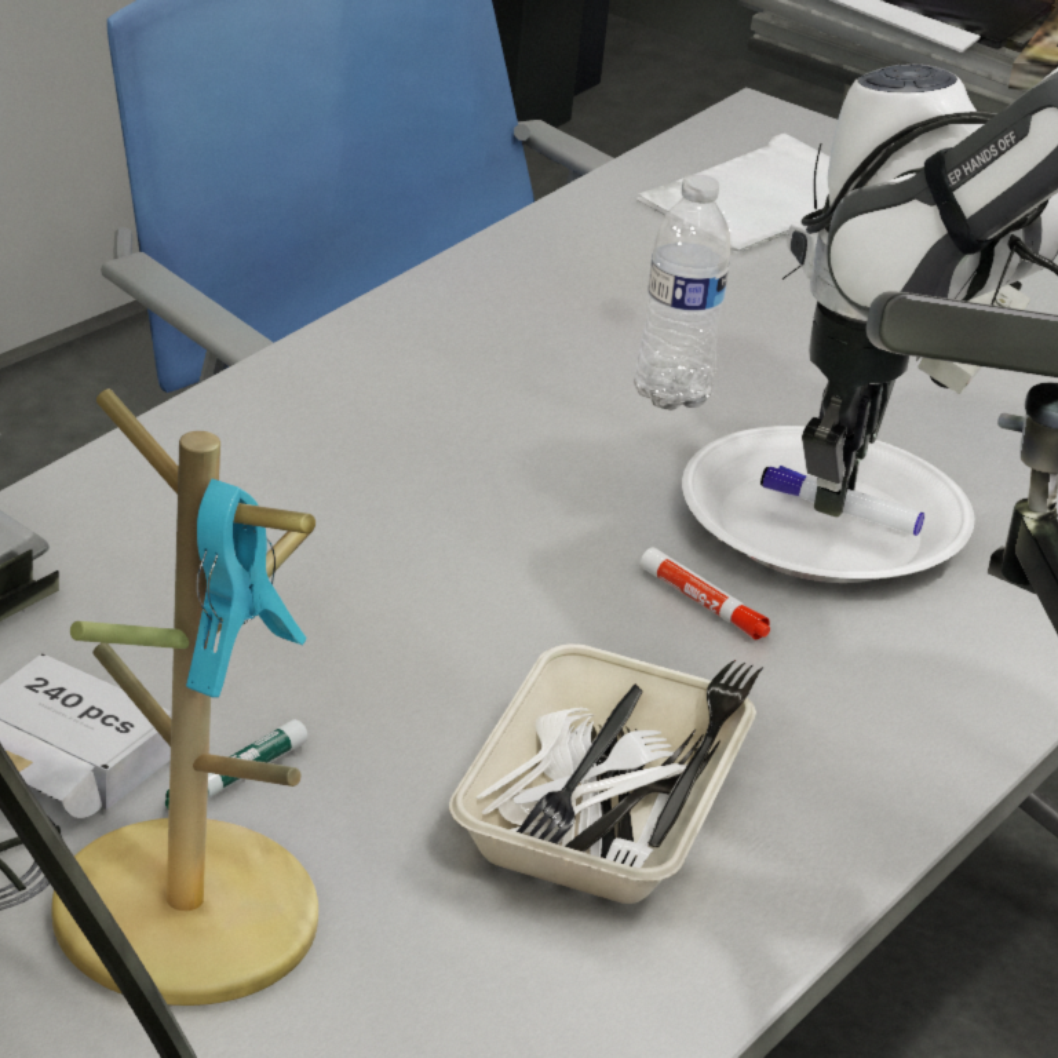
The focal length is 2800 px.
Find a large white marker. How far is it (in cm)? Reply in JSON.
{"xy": [903, 518], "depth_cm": 212.7}
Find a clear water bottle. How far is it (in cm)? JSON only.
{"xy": [695, 305], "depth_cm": 225.2}
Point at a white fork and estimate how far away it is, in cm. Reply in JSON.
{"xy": [630, 745], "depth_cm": 187.8}
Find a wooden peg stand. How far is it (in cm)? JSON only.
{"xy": [255, 926], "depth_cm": 172.6}
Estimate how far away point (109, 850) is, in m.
1.778
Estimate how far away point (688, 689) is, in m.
1.918
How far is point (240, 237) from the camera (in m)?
2.740
